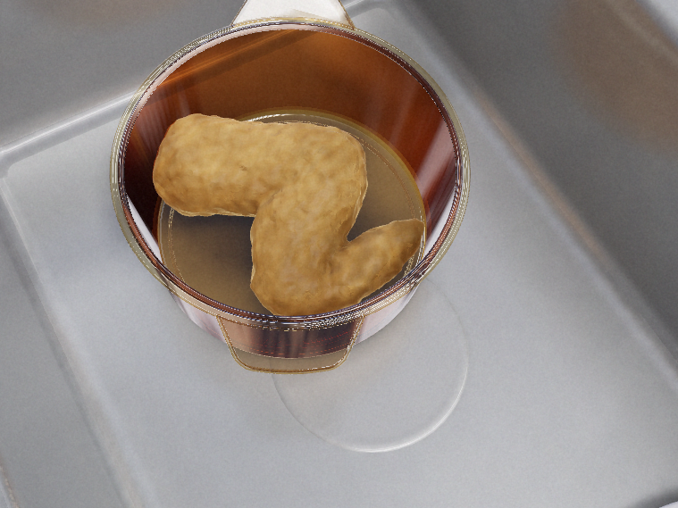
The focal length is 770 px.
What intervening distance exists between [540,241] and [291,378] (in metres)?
0.082

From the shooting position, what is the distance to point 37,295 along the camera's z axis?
0.206m

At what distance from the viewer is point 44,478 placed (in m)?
0.141

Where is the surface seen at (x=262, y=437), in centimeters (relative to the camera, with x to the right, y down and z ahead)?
(-2.0, 4.7, 19.6)

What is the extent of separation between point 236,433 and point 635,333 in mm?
112

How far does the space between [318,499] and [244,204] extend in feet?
0.255

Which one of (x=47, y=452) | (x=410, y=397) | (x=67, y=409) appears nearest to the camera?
(x=47, y=452)

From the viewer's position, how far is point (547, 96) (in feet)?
0.694

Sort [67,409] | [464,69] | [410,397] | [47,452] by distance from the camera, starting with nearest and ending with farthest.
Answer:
[47,452], [67,409], [410,397], [464,69]

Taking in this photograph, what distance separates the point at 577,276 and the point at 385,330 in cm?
5.8

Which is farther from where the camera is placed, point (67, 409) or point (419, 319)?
point (419, 319)

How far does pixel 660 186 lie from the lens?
18.8 cm

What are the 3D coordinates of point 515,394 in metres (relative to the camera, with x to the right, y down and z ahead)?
(0.047, 0.037, 0.204)

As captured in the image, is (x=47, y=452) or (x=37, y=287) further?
(x=37, y=287)

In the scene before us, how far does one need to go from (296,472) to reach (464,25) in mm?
138

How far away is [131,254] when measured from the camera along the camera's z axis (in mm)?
215

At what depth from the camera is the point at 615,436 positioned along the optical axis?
201 millimetres

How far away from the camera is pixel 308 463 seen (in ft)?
0.637

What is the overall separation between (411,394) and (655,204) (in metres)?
0.078

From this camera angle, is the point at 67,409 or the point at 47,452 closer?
the point at 47,452

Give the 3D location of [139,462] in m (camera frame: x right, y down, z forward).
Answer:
(-0.050, 0.052, 0.192)

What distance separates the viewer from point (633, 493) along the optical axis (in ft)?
0.640

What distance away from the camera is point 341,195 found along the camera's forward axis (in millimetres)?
199
